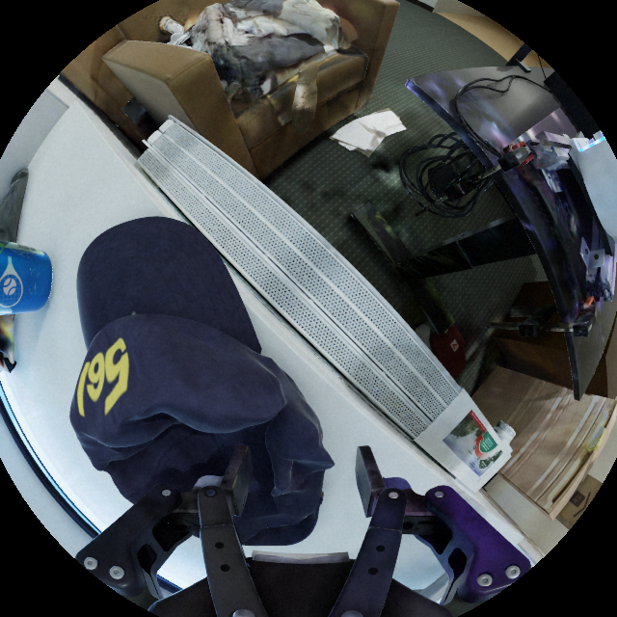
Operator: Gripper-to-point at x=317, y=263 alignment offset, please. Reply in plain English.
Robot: Needs 1.5 cm to the right and 14.0 cm up to point at the point at x=317, y=263.
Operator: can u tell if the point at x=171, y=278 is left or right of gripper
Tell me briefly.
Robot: From what I can see, left.
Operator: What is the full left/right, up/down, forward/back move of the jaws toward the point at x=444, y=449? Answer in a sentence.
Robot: Move the gripper 25.3 cm to the right, 18.0 cm down and 20.4 cm forward.
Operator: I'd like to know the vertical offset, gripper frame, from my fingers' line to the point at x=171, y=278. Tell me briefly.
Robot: Just 10.4 cm up.
